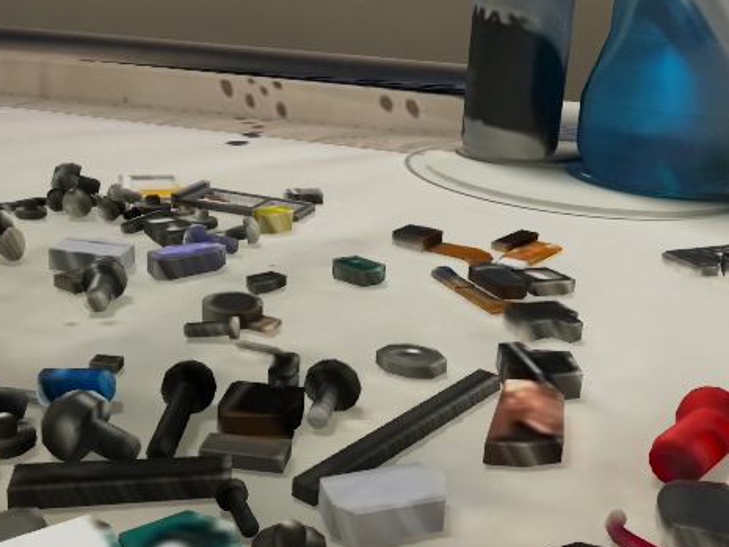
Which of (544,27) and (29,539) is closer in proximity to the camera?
(29,539)

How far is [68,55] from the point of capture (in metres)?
0.379

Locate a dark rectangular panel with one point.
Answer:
[3,61]

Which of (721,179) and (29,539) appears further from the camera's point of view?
(721,179)

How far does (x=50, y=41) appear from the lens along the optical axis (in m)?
0.431

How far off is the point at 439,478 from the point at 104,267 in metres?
0.080

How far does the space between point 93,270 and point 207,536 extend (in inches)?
3.04

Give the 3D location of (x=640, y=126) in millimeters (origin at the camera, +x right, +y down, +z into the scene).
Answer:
(81, -43, 261)

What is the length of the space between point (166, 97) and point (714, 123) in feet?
0.687

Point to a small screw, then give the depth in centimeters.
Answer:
(71,417), 10.7 centimeters

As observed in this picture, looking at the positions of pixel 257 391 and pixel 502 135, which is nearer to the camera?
pixel 257 391

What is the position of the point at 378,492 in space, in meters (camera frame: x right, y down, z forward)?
(0.002, 0.024, 0.100)

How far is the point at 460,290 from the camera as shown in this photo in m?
0.175

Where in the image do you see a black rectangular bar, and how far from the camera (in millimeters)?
[129,488], 102 millimeters

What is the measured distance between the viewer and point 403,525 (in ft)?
0.322

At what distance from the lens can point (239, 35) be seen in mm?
661

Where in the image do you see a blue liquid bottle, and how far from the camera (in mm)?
(690, 49), 255 mm

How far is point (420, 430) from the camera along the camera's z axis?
0.391 ft

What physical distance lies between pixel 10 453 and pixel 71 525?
21 millimetres

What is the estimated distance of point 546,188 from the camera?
0.261 m

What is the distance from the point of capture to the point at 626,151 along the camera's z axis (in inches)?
10.46
